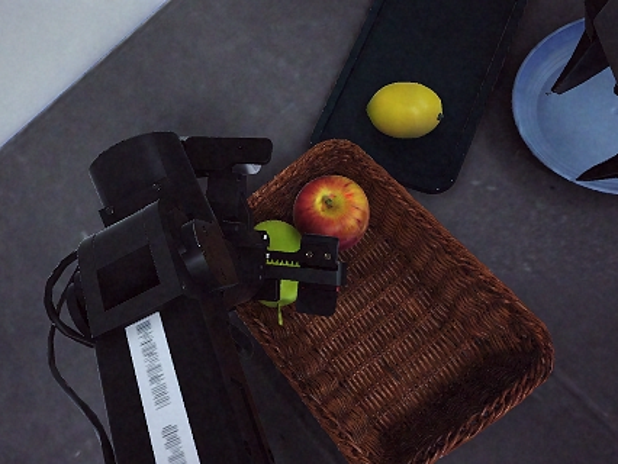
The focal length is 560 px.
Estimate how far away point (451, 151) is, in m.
0.585
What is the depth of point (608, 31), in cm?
31.4
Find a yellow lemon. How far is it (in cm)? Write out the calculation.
Pixel: (418, 110)
Edge pixels: (367, 110), (442, 110)
Size in the image = 442 - 367 = 75 px
Real size ≈ 7.4 cm
Depth = focal length × real size / size in the image = 560 × 7.4 / 75 = 55.3 cm
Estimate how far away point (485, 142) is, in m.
0.584
